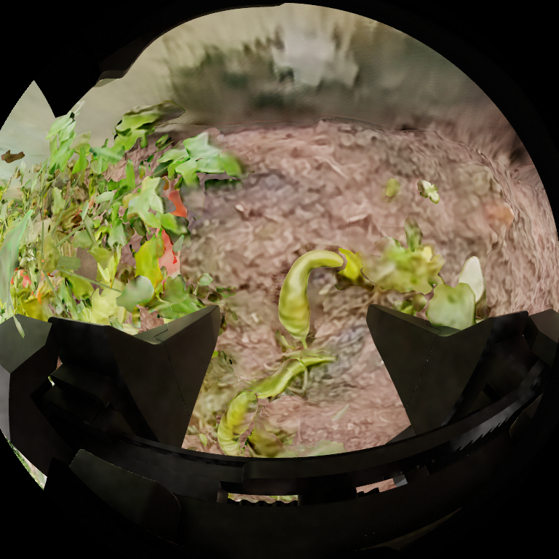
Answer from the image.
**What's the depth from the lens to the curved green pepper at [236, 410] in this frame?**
148 mm

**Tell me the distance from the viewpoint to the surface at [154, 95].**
87 mm

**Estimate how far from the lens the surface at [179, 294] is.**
118 mm

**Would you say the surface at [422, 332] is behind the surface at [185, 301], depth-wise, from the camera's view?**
no

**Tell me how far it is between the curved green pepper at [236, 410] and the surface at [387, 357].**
123 mm

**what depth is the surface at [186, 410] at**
67 mm

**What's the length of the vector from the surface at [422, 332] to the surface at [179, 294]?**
122 mm

